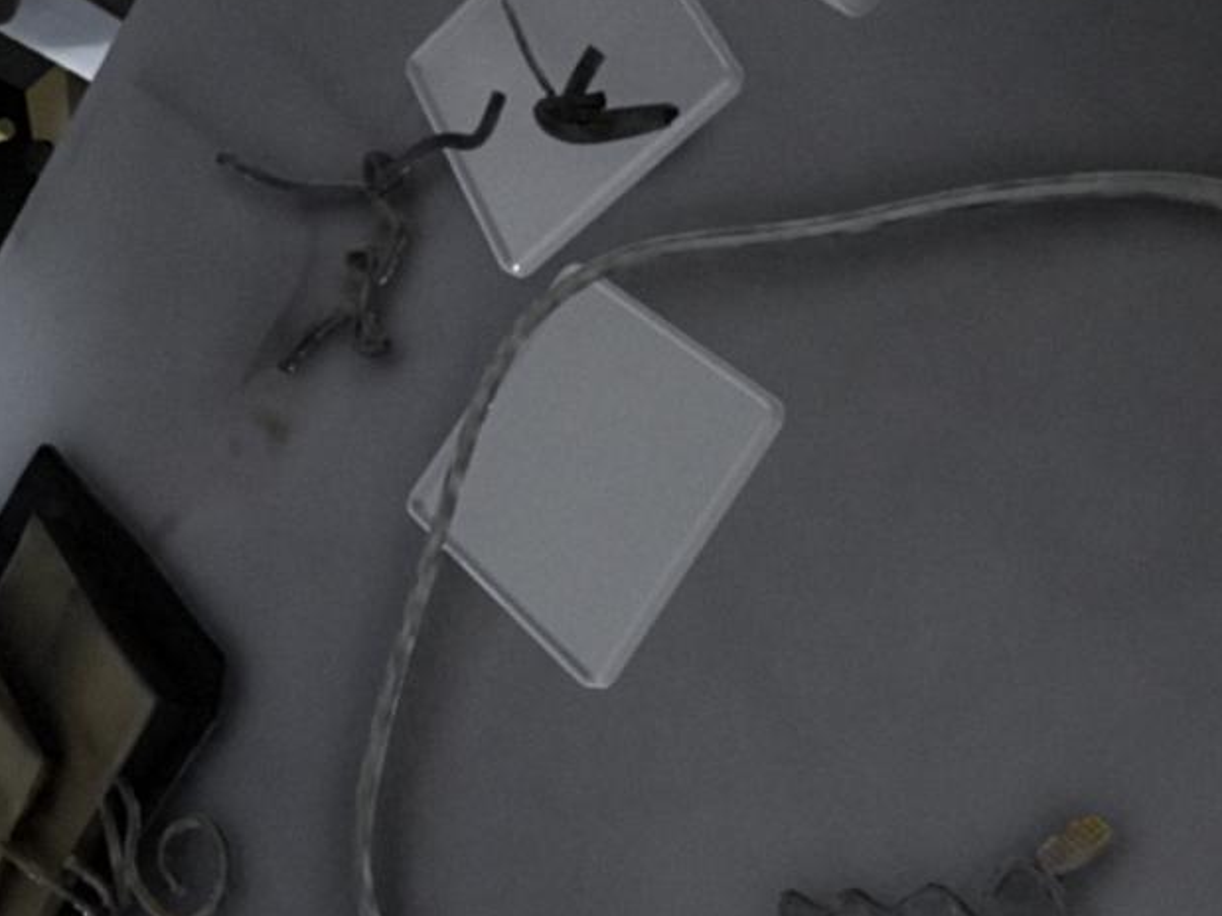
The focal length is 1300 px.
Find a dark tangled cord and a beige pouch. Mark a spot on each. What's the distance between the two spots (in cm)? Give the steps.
Dark tangled cord: pixel (366, 310), depth ≈ 25.2 cm
Beige pouch: pixel (62, 614), depth ≈ 27.1 cm
Difference in the image plane ≈ 8.9 cm
Depth difference = 27.1 - 25.2 = 1.9 cm
Total distance = √(difference in the image plane² + depth difference²) = √(8.9² + 1.9²) = 9.1 cm
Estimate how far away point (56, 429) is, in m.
0.309
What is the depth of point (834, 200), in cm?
20.3
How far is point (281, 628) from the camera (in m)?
0.256
